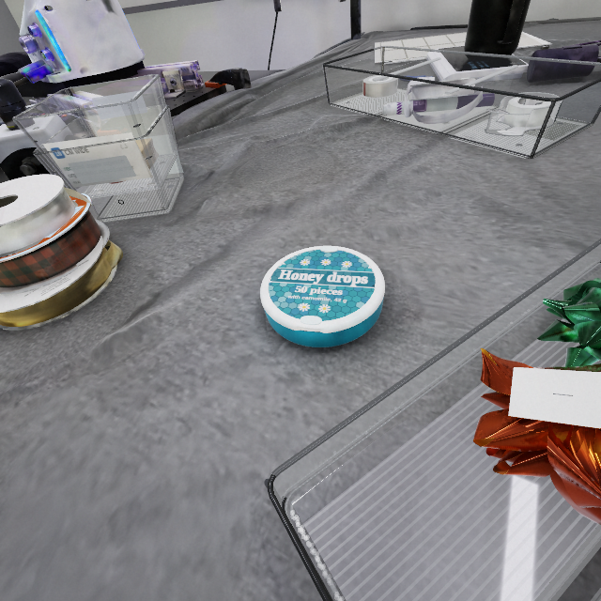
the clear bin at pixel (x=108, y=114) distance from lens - 26.6 centimetres
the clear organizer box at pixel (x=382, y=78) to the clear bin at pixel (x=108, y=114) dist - 32.4 centimetres
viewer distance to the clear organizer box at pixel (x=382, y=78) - 42.2 centimetres
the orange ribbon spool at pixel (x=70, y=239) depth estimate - 24.4 centimetres
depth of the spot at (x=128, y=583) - 13.1 centimetres
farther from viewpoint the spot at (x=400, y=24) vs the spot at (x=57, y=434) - the spot at (x=400, y=24)
